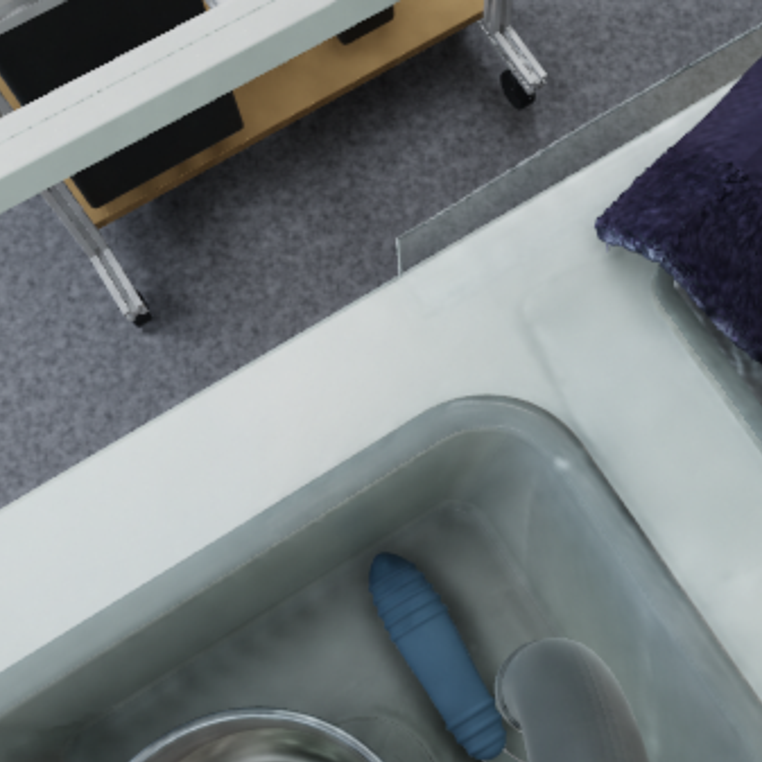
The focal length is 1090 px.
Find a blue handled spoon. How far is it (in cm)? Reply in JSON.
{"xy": [417, 643], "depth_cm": 39.9}
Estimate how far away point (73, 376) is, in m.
1.041
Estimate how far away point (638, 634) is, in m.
0.368
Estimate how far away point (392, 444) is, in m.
0.363
